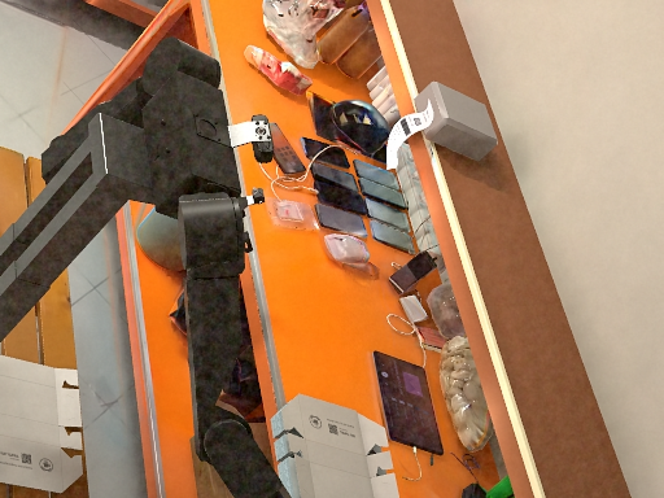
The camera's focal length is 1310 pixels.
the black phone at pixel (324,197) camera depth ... 3.48 metres
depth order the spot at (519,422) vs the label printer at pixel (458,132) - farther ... The label printer at pixel (458,132)
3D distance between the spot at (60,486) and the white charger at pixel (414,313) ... 1.03 metres
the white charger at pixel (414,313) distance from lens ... 3.43 metres
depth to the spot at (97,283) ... 4.06 metres
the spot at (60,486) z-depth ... 2.93 metres
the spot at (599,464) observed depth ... 2.94 metres
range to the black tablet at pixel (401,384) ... 3.22 metres
